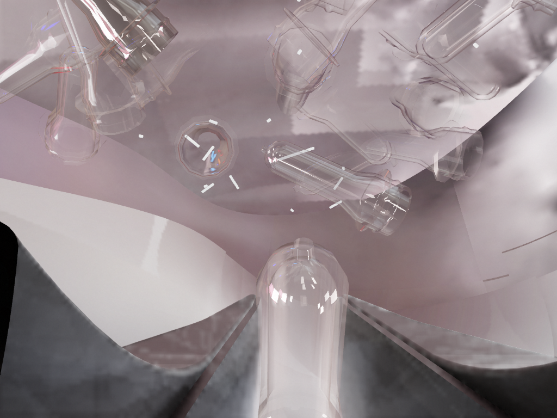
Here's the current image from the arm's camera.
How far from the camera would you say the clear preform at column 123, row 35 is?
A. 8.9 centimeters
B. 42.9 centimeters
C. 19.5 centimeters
C
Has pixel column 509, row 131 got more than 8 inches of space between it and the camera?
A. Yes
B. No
A
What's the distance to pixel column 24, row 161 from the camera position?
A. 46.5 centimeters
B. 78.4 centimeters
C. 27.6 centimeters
C
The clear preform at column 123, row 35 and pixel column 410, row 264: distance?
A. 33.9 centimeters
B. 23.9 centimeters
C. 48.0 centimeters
B
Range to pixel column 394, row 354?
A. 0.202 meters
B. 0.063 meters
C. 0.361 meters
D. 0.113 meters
B
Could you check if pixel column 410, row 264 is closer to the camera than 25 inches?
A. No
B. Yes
B
